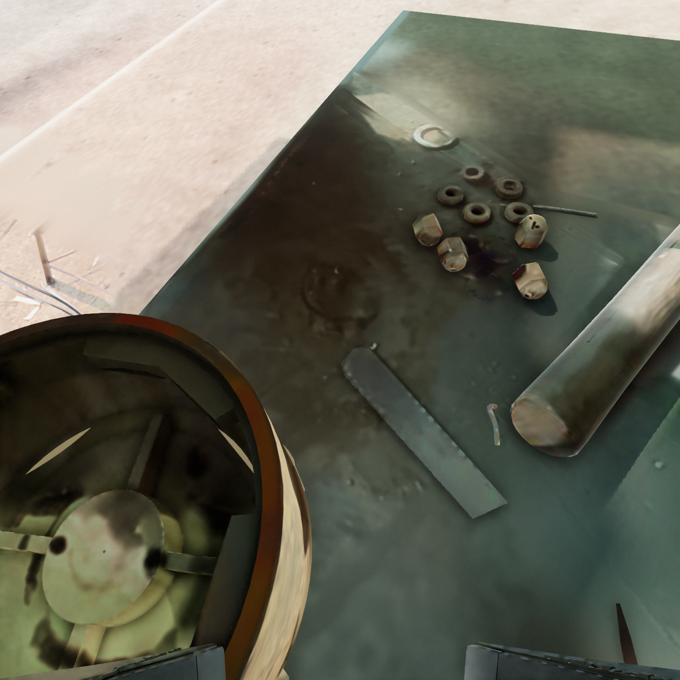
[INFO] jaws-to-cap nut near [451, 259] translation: right: 7.3 cm, up: 7.7 cm and forward: 21.5 cm
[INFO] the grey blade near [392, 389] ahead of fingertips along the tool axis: 16.7 cm
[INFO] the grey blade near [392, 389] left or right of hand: right
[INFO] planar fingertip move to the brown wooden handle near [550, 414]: right: 9.6 cm and up: 0.4 cm
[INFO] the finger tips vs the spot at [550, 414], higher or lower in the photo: lower
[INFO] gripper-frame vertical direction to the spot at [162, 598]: down
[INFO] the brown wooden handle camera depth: 19.8 cm
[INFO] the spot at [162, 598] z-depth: 14.5 cm
